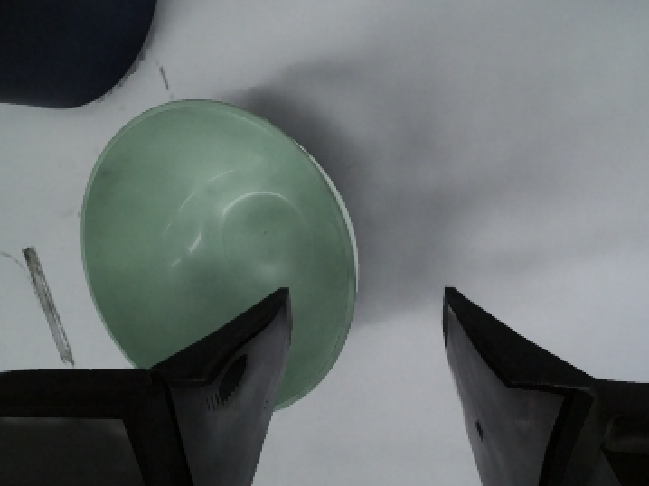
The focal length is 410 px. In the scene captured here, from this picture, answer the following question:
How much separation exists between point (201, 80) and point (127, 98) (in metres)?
0.052

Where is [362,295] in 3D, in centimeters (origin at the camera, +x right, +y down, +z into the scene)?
(2.0, 2.7, 21.1)

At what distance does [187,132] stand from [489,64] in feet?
0.443

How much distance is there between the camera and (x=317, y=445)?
0.240 m

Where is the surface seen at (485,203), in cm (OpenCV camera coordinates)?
(7.2, -1.8, 17.9)

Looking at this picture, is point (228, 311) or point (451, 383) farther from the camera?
point (228, 311)

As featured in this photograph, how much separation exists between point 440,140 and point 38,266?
0.284 metres

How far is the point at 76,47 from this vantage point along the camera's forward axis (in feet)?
0.660

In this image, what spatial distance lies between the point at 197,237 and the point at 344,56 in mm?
122

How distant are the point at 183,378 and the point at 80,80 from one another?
205 millimetres

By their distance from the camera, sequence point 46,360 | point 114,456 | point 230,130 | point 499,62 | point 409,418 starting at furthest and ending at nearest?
1. point 46,360
2. point 409,418
3. point 230,130
4. point 499,62
5. point 114,456

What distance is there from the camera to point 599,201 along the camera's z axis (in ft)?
0.532

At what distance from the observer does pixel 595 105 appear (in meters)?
0.156

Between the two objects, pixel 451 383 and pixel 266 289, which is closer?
pixel 451 383

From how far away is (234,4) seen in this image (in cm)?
20.7

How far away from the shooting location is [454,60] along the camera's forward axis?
6.82 inches

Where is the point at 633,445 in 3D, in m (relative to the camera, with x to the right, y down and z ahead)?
(0.039, 0.025, 0.049)

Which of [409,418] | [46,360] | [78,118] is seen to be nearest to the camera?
[409,418]

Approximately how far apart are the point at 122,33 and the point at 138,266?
0.386 feet

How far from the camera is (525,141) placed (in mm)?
169

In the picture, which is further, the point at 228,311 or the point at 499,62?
the point at 228,311

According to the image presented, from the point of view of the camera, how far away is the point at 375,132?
19.2 cm

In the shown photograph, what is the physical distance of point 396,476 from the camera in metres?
0.224
